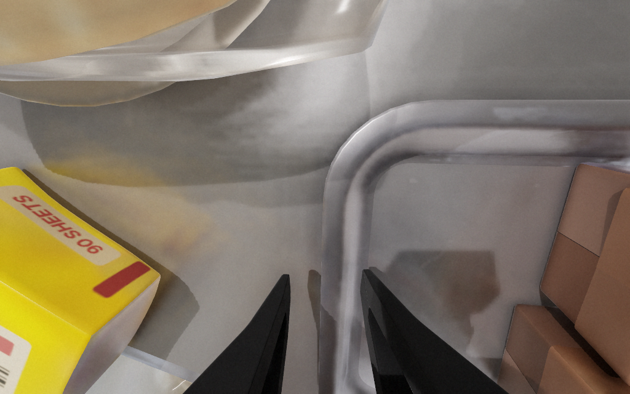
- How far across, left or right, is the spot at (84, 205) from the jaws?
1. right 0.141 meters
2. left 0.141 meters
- 2
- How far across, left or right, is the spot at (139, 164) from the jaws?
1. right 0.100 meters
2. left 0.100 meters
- 2
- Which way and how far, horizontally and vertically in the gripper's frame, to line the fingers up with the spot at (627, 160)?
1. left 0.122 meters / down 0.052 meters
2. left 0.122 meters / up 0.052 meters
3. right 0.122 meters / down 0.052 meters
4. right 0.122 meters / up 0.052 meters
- 4
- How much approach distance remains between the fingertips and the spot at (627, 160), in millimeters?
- 15 millimeters.
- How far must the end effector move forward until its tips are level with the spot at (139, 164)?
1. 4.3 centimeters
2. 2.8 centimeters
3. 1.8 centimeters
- 1
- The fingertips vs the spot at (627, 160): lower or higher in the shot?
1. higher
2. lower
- 2
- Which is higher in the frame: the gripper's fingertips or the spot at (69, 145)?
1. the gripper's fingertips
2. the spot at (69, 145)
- 2
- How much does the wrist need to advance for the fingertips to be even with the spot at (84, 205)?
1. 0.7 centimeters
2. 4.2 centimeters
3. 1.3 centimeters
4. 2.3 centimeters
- 2
